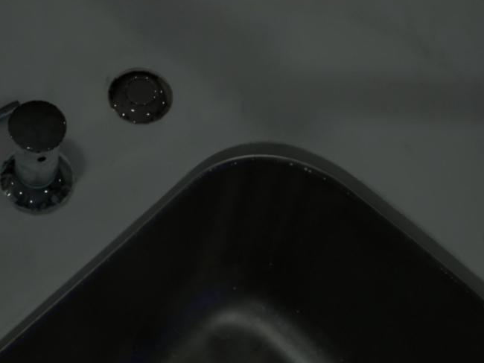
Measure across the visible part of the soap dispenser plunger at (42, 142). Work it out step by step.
Physical size: about 3.0 cm
Opposite edges: (13, 142), (60, 142)
Size in pixels = 60 - 13 = 47 px
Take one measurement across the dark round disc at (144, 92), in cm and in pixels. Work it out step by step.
Physical size: about 2.3 cm
Opposite edges: (125, 92), (157, 92)
Size in pixels = 157 - 125 = 32 px
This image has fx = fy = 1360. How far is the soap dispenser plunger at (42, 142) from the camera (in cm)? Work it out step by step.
Distance = focal length * physical size / size in pixels = 1360 * 3.0 / 47 = 86.8 cm
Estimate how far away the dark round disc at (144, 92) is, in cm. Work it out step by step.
Distance = focal length * physical size / size in pixels = 1360 * 2.3 / 32 = 97.7 cm
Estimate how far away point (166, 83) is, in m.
1.00
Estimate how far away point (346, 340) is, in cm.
114.7
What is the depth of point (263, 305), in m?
1.18
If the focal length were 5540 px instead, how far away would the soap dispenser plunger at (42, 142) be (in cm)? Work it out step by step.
Distance = focal length * physical size / size in pixels = 5540 * 3.0 / 47 = 353.6 cm
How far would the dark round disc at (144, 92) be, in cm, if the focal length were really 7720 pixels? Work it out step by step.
Distance = focal length * physical size / size in pixels = 7720 * 2.3 / 32 = 554.9 cm
